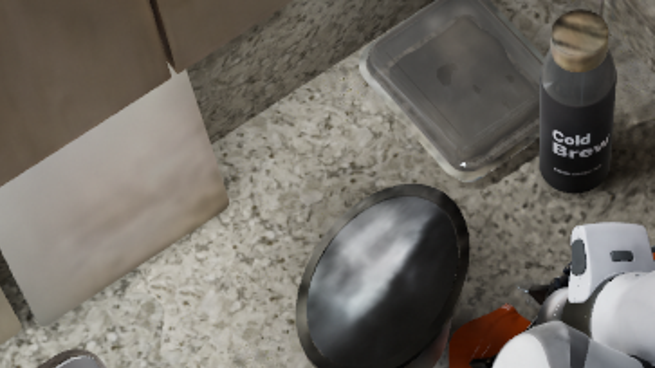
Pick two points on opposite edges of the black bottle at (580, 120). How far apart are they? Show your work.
Actual size ≈ 6.9 cm
Edge pixels: (539, 120), (613, 120)
Apparent size = 613 − 539 = 74 px
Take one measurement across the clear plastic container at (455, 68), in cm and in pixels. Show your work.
Actual size ≈ 17.8 cm
Edge pixels: (411, 18), (521, 142)
Apparent size = √((521 − 411)² + (142 − 18)²) = 166 px
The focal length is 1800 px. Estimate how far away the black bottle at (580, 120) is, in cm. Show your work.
Distance = focal length × actual size / apparent size = 1800 × 6.9 / 74 = 167.8 cm
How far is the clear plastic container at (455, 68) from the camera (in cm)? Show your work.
Distance = focal length × actual size / apparent size = 1800 × 17.8 / 166 = 193.0 cm
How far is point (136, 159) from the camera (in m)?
1.75
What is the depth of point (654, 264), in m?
1.52
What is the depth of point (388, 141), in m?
1.88
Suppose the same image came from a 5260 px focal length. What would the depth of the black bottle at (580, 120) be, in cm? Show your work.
Distance = focal length × actual size / apparent size = 5260 × 6.9 / 74 = 490.5 cm
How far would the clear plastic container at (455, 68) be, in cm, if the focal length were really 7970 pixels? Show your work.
Distance = focal length × actual size / apparent size = 7970 × 17.8 / 166 = 854.6 cm
